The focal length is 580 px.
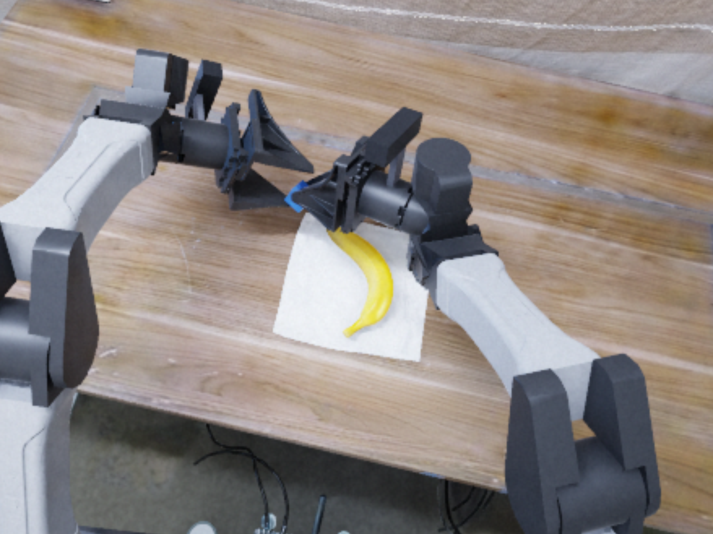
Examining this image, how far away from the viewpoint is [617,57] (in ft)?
3.388

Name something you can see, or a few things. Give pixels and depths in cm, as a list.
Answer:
- yellow toy banana (366,254): 82.0 cm

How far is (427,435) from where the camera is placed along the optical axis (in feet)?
2.487

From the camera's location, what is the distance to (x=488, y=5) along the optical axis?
978 millimetres

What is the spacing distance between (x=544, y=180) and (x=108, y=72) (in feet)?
2.467

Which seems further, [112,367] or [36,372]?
[112,367]

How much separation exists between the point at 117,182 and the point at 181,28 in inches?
24.24

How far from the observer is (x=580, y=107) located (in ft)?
3.388

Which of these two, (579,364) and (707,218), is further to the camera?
(707,218)

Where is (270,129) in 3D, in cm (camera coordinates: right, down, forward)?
(-10.6, -17.0, 70.5)

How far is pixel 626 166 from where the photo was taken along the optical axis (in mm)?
985

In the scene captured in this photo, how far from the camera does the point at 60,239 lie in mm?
408

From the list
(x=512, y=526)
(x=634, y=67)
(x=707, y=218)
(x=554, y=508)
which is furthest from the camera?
(x=512, y=526)

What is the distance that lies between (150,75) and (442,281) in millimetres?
386

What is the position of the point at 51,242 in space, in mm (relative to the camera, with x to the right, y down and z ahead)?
(-215, -17, 405)

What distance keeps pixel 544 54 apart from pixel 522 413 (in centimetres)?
82.9

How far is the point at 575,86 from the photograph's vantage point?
1.054 metres

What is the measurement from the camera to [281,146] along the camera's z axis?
69.3cm
